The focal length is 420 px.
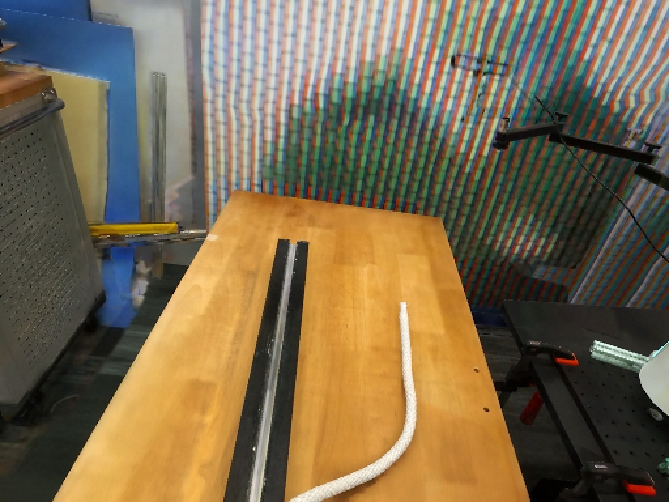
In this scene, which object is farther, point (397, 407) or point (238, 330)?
point (238, 330)

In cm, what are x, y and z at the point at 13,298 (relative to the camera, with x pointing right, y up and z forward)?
(-85.0, -12.6, 110.7)

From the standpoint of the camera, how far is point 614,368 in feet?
2.542

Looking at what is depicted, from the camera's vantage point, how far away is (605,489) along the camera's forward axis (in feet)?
1.937

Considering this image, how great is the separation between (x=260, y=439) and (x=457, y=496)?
27.3 cm

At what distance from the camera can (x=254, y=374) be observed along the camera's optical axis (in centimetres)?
60.8

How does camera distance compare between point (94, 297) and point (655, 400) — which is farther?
point (94, 297)

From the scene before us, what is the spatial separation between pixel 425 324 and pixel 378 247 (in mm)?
271

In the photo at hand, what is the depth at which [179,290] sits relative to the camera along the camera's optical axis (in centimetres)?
81.8

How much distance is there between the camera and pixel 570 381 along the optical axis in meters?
0.736

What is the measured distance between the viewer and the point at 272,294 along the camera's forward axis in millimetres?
755

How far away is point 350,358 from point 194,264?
1.309 feet

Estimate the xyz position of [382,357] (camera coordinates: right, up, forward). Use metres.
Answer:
(0.085, -0.189, 0.741)

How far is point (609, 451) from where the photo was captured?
0.629m

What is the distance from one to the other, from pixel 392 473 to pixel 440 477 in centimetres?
6.8

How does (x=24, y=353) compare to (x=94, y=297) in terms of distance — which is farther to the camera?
(x=94, y=297)

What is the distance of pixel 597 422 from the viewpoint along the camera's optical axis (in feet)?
2.197
